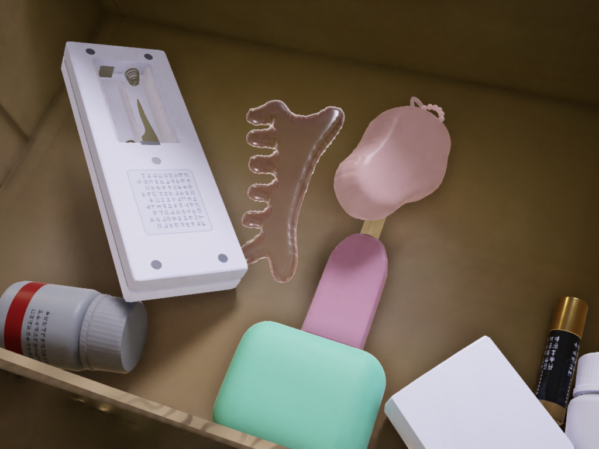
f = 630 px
Estimate the distance from the camera to the white remote at [146, 221]. (in centimetres) Answer: 23.2
Depth to the black gold battery at [552, 386], please. (in centimetres) Answer: 21.0
If I'm looking through this camera, how far away is the pink rounded bar at [346, 323], in centimetres? Answer: 22.8
Tell me how far it is between the white remote at [146, 221] and the black gold battery at [552, 386]. (in centimetres) Answer: 15.2
Assess if pixel [532, 89] is at a larger distance from the camera than pixel [355, 211]. Return a boolean. Answer: true
Depth check: which is nearer the camera, pixel [327, 31] or pixel [236, 394]? Answer: pixel [236, 394]
